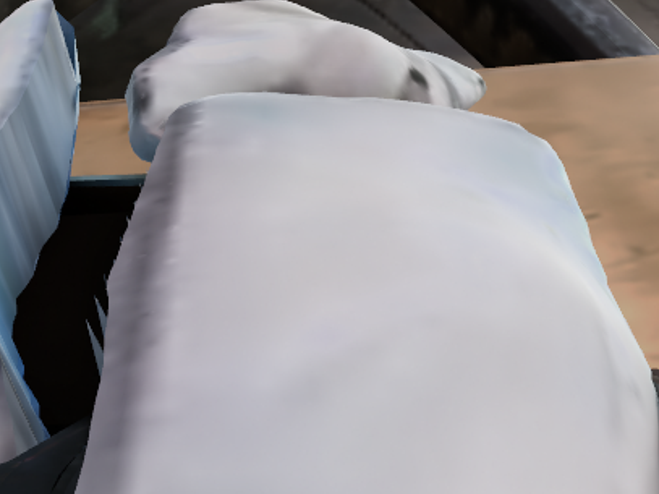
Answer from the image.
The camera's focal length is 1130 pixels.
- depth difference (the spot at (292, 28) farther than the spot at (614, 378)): 0.070 m
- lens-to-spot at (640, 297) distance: 0.284 m
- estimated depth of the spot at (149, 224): 0.124 m
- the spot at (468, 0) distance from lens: 0.436 m
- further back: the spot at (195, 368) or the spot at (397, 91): The spot at (397, 91)
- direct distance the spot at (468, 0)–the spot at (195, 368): 0.360 m
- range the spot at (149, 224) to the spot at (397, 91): 0.066 m
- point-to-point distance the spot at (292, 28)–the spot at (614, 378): 0.092 m
